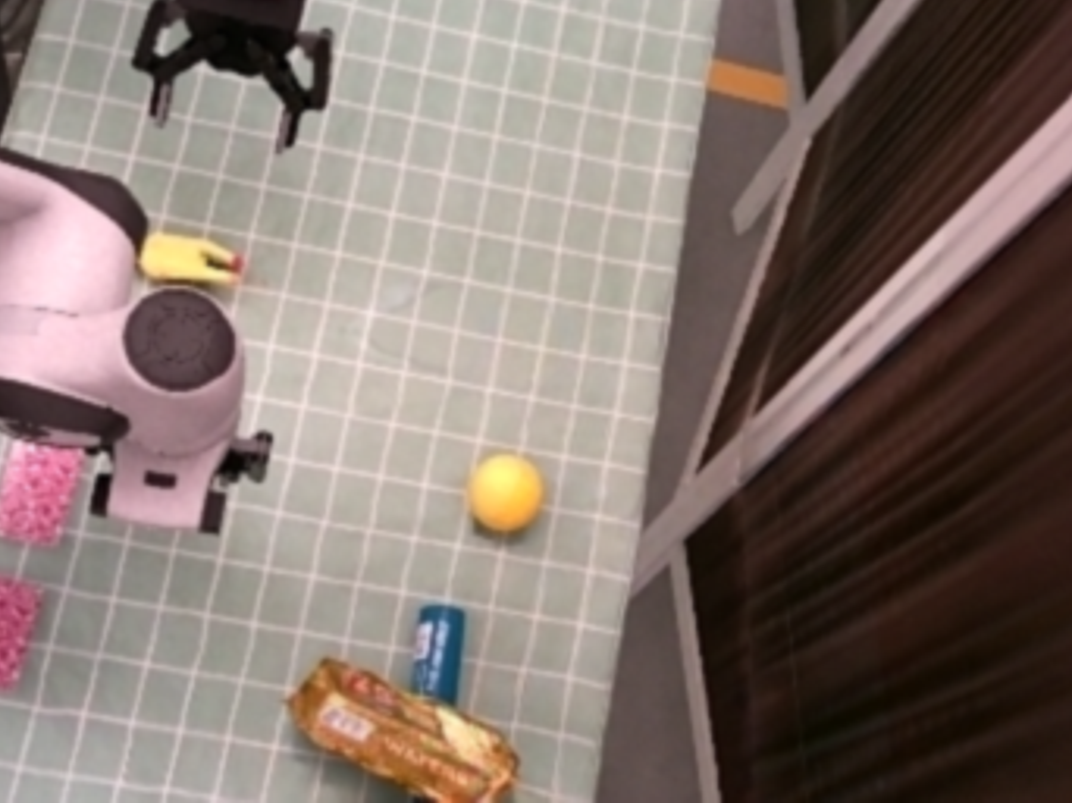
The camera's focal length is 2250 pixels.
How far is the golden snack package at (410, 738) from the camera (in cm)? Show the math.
Real span ≈ 18.6 cm
Edges: (301, 684), (510, 788)
Span in pixels = √((510 - 301)² + (788 - 684)²) = 233 px
Distance = focal length · real span / span in pixels = 2250 · 18.6 / 233 = 179.6 cm
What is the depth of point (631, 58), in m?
2.11
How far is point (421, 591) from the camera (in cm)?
188.4
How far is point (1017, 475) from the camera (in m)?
1.50
